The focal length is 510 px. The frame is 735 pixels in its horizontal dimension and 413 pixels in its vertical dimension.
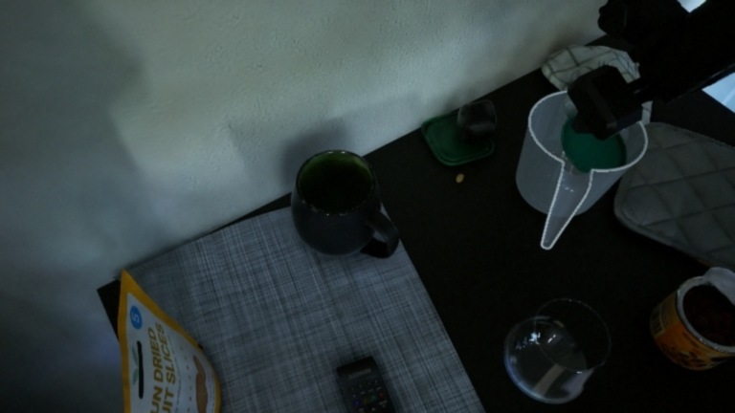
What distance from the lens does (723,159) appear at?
71.0 cm

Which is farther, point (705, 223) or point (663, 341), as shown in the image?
point (705, 223)

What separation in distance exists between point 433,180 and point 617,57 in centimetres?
31.9

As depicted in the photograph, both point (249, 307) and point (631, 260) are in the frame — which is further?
point (631, 260)

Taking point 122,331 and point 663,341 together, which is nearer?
point 122,331

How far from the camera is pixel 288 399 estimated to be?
1.748 feet

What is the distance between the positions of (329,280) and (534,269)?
250mm

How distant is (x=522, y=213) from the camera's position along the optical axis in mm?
674

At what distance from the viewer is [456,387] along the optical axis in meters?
0.545

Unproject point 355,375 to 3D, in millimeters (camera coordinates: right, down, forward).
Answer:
(-12, 174, 530)

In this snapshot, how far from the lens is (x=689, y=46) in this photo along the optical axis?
431mm

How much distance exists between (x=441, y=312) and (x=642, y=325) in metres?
0.232

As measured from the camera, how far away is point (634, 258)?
0.642 meters

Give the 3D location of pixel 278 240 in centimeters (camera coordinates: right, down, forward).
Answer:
(-11.0, 4.2, 63.7)

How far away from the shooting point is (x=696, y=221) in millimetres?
652

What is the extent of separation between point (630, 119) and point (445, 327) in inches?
11.33

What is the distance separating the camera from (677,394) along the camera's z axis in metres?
0.550
